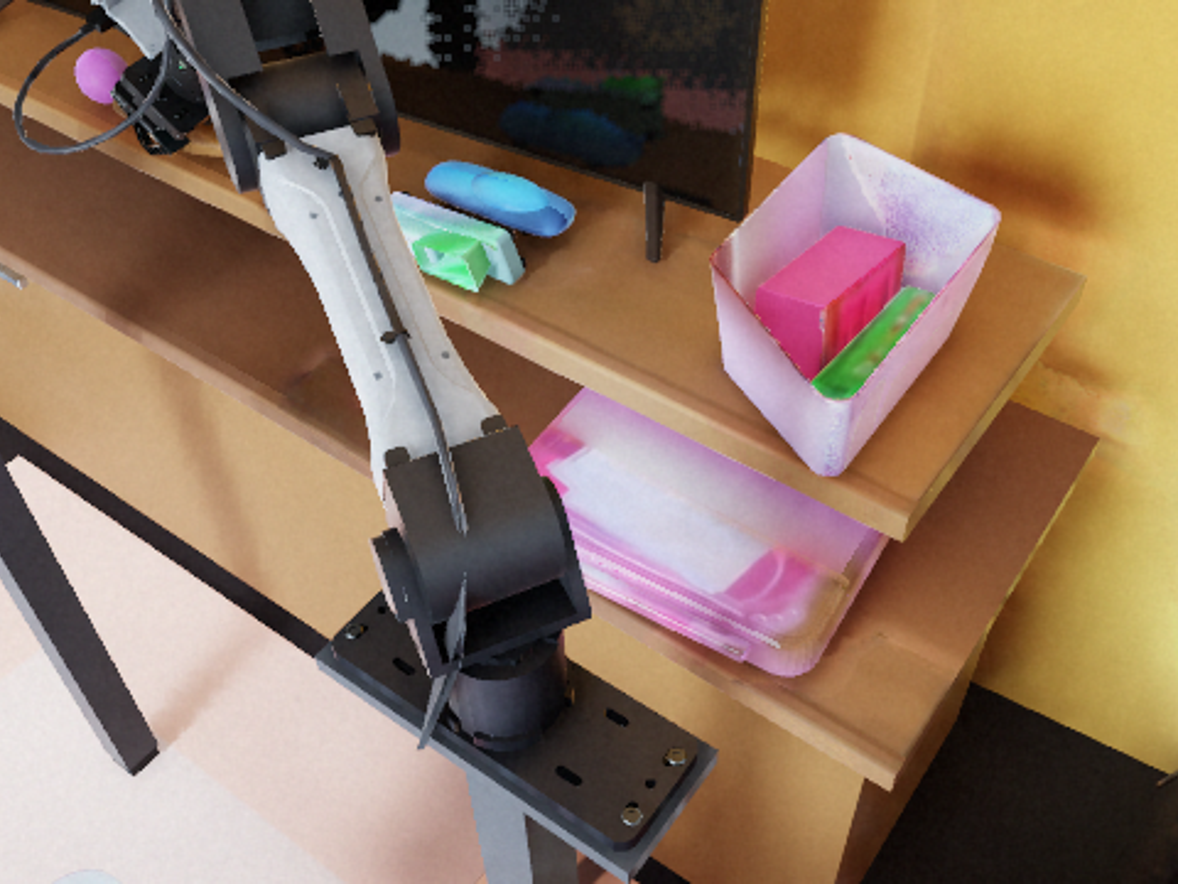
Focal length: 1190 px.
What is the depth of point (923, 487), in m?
0.757
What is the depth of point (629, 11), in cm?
84.8
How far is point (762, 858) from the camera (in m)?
1.079
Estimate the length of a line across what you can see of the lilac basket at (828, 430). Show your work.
Real span ~ 20.3 cm
Edge pixels: (750, 397), (927, 172)
Span in the image = sqrt((927 - 750)**2 + (397 - 172)**2) = 286 px
